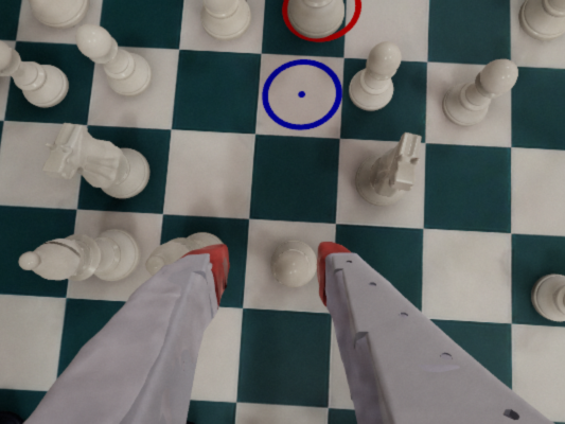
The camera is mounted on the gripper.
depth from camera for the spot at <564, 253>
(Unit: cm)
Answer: Estimated at 13.0 cm.
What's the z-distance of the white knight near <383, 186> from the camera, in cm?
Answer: Looks like 11.9 cm.
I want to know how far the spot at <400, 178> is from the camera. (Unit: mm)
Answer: Maybe 100 mm.
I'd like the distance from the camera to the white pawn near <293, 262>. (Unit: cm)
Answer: 10.7 cm, roughly.
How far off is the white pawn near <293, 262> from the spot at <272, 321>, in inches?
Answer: My estimate is 1.7 in.
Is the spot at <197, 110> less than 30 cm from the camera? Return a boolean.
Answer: True
